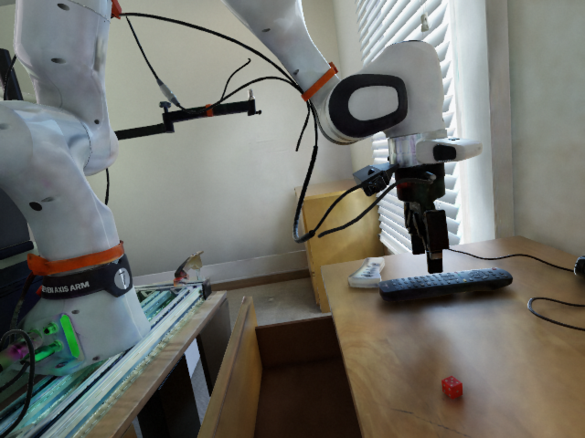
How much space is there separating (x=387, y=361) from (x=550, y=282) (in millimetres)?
340

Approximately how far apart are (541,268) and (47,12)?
86.1 centimetres

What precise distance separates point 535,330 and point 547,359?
0.203ft

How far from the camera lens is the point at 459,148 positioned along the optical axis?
0.448 metres

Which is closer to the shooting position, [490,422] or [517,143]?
[490,422]

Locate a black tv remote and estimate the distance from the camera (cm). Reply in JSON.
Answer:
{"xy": [451, 285], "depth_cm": 54.5}

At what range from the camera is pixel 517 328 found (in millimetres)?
442

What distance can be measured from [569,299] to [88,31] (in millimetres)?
786

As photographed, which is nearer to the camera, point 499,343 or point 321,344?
point 499,343

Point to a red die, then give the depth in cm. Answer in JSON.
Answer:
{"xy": [452, 390], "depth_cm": 34.2}

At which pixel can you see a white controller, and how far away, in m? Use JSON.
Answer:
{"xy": [366, 270], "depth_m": 0.667}

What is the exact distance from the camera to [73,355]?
0.493m

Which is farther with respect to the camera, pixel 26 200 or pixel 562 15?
pixel 562 15

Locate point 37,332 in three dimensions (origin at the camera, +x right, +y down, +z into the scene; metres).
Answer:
(-0.393, 0.176, 0.514)

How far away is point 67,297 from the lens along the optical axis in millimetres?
496

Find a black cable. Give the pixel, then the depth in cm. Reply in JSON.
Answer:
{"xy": [531, 300], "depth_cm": 46.9}

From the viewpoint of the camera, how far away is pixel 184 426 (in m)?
0.592

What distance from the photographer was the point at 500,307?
0.500 m

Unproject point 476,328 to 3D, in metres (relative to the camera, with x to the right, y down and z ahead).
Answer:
(0.253, 0.151, 0.456)

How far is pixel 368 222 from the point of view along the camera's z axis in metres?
2.038

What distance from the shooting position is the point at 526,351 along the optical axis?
39.7cm
